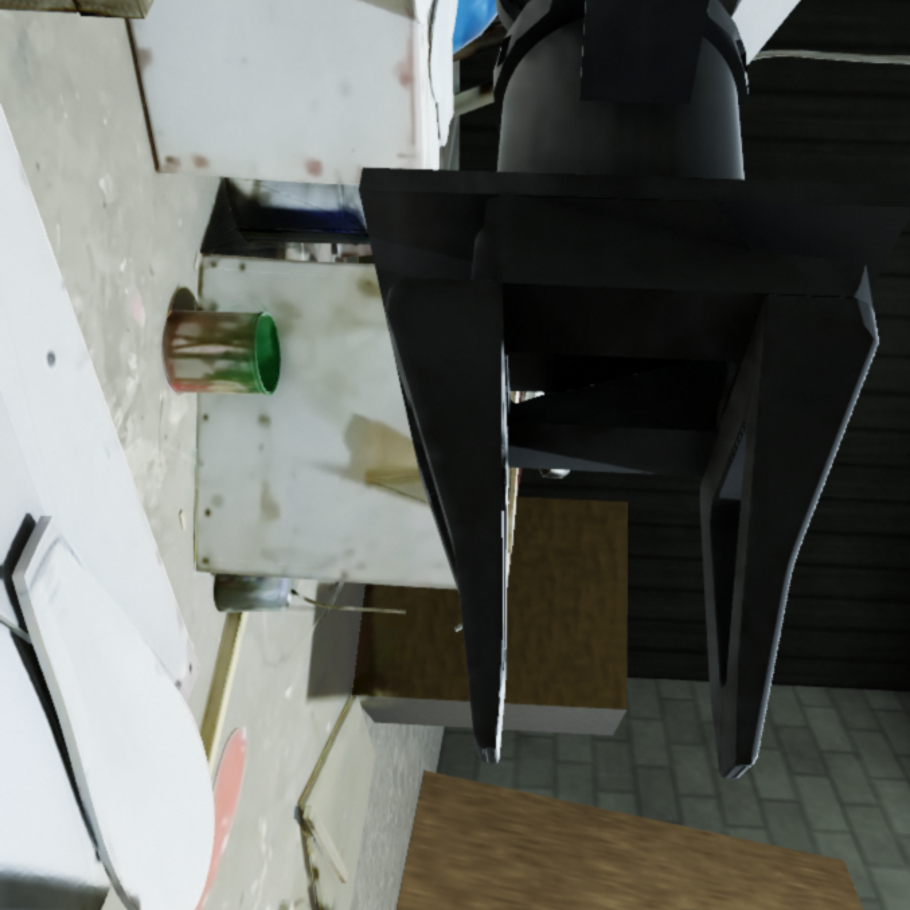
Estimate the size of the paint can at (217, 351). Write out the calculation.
Real span ≈ 14.7 cm
Edges: (161, 351), (280, 353)
Span in pixels = sqrt((280 - 161)^2 + (353 - 351)^2) = 119 px
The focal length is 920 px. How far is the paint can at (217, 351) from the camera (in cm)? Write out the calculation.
Depth = focal length * real span / span in pixels = 920 * 14.7 / 119 = 113.6 cm
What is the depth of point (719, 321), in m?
0.167
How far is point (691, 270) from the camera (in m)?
0.164
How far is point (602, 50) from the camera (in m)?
0.159
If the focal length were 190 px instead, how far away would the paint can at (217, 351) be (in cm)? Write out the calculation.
Depth = focal length * real span / span in pixels = 190 * 14.7 / 119 = 23.5 cm
